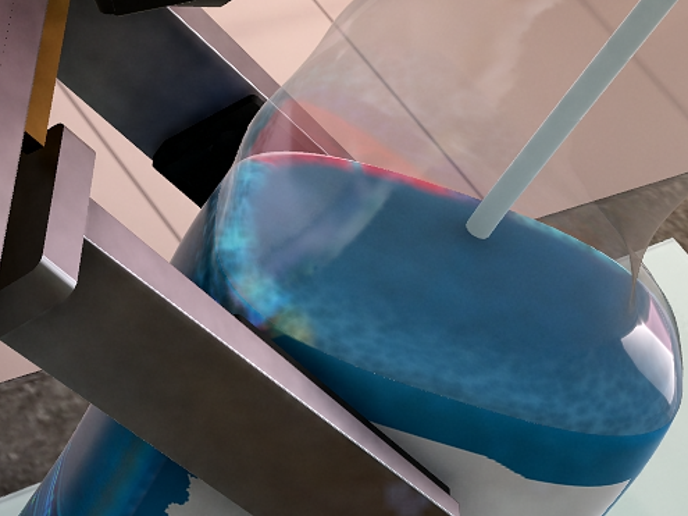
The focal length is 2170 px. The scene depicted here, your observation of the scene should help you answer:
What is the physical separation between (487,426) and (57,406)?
0.199 meters

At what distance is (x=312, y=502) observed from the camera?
330 mm

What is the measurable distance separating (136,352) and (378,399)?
41 mm

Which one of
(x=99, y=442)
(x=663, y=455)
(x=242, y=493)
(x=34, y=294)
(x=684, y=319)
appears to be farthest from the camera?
(x=684, y=319)

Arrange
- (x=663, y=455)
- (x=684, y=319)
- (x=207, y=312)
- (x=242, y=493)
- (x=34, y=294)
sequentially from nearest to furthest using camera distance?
(x=34, y=294) → (x=207, y=312) → (x=242, y=493) → (x=663, y=455) → (x=684, y=319)

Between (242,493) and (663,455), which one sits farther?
(663,455)

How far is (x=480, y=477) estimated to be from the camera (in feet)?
1.104

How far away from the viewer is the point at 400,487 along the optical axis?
32.7 cm

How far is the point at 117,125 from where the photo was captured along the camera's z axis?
0.350 meters

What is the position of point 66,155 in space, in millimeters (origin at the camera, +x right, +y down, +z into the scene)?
(-36, -13, 279)

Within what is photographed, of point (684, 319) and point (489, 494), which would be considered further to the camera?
point (684, 319)

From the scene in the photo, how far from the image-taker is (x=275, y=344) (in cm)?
31.5

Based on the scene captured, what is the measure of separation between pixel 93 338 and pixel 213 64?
0.059 metres

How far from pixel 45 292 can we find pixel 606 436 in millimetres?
103

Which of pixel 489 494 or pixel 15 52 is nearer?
pixel 15 52

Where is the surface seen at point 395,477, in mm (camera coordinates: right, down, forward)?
(8, 33, 325)

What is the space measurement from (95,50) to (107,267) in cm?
6.0

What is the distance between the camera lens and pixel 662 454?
57.0cm

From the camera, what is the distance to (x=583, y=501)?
0.345 m

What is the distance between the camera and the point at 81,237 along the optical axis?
0.273 m

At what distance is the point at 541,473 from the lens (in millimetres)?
336

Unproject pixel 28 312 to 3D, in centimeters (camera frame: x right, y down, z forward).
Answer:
(-3.9, 0.7, 26.9)
